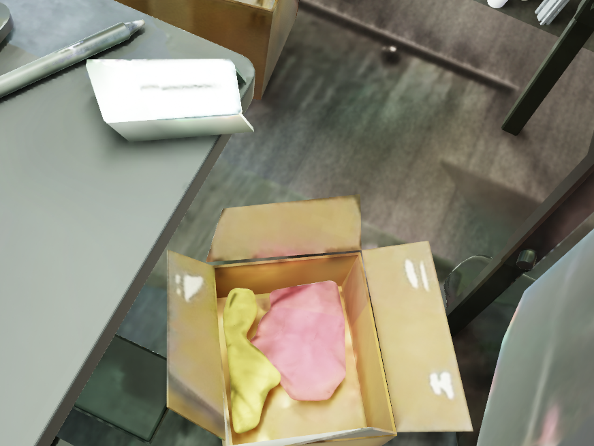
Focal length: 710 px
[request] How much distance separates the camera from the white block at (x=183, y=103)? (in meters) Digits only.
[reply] 0.40
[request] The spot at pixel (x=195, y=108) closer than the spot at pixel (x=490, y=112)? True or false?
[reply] True
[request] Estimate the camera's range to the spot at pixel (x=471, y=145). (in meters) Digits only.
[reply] 1.34
